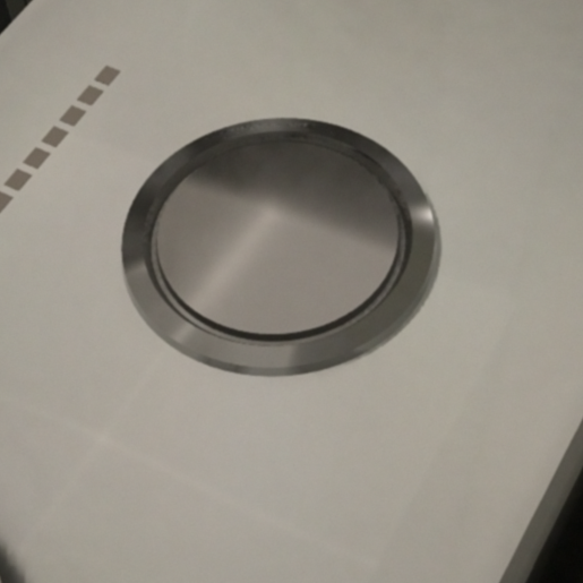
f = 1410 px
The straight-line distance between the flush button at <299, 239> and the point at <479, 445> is 0.058 m.
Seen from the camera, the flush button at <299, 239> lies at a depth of 0.290 m.
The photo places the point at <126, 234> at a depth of 0.294 m.
